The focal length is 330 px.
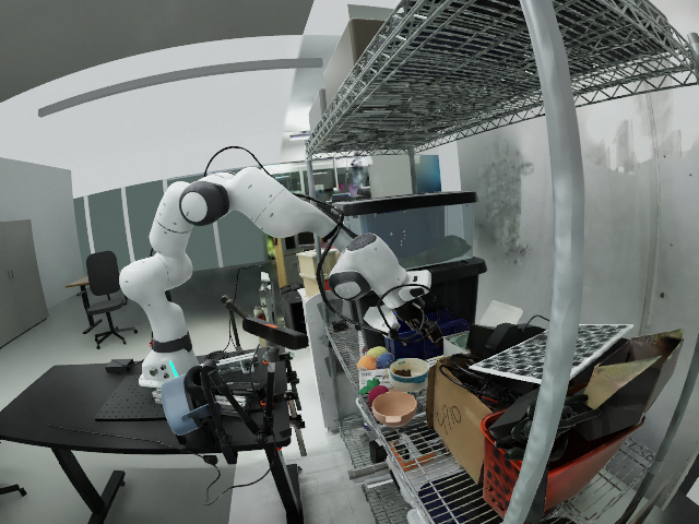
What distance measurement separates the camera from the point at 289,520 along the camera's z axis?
1060 mm

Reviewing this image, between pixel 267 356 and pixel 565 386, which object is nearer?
pixel 565 386

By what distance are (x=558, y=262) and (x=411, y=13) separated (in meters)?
0.335

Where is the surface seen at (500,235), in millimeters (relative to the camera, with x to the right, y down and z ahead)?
(887, -157, 1795)

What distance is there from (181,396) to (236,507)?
1.005m

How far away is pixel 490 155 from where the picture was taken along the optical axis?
174.7cm

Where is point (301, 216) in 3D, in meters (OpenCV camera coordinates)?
(-0.108, -0.103, 0.743)

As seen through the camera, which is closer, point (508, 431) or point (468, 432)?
point (508, 431)

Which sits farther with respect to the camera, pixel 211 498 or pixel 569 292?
pixel 211 498

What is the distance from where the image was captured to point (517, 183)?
1.587m

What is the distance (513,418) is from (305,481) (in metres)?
1.401

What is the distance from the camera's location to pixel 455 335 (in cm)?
101.1

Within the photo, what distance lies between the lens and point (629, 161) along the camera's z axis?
912mm

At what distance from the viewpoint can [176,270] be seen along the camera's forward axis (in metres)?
0.861

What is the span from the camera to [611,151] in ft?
3.239

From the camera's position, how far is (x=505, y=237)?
1.760 metres

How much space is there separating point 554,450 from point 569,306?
0.384 metres
